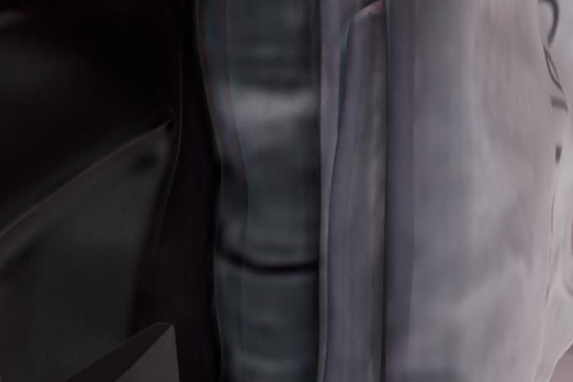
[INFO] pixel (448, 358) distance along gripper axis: 6.5 cm
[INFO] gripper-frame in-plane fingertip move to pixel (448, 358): 1.7 cm to the right, 5.7 cm down
